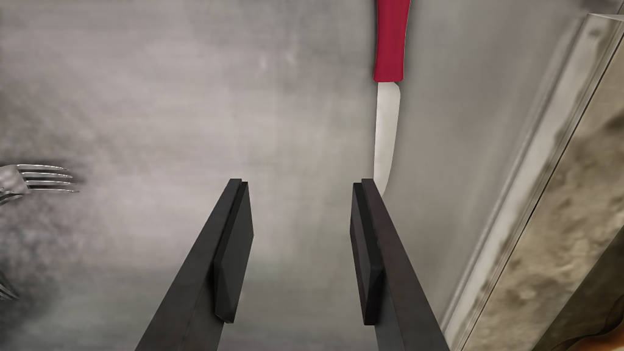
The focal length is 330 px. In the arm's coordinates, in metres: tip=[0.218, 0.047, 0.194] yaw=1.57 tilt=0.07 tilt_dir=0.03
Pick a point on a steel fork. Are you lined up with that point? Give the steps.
Steel fork: at (17, 178)
Spot straight below the gripper: (305, 100)
Gap right in the picture ≈ -0.211 m
Gap up in the picture ≈ -0.057 m
Picture right, in the arm's axes = (cos(yaw), sin(yaw)) = (cos(1.57), sin(1.57)) = (0.001, 1.000)
Picture up, in the arm's axes = (-sin(yaw), cos(yaw)) = (-1.000, 0.001)
Move = gap right × picture right + gap up × picture up = -0.211 × (0.001, 1.000) + (-0.057) × (-1.000, 0.001) = (0.057, -0.211) m
New position = tip + move = (0.218, 0.047) + (0.057, -0.211) = (0.275, -0.164) m
Length of the move = √(0.057² + (-0.211)²) = 0.219 m
Lined up (within 0.02 m)? 0.219 ≥ 0.02, so no
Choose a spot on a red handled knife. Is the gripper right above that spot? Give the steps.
Red handled knife: at (389, 69)
Spot straight below the gripper: (305, 100)
Gap right in the picture ≈ 0.049 m
Gap up in the picture ≈ 0.021 m
Picture right, in the arm's axes = (cos(yaw), sin(yaw)) = (cos(1.57), sin(1.57)) = (0.001, 1.000)
Picture up, in the arm's axes = (-sin(yaw), cos(yaw)) = (-1.000, 0.001)
Move = gap right × picture right + gap up × picture up = 0.049 × (0.001, 1.000) + 0.021 × (-1.000, 0.001) = (-0.021, 0.049) m
New position = tip + move = (0.218, 0.047) + (-0.021, 0.049) = (0.197, 0.096) m
Length of the move = √((-0.021)² + 0.049²) = 0.053 m
Lined up (within 0.02 m)? 0.053 ≥ 0.02, so no
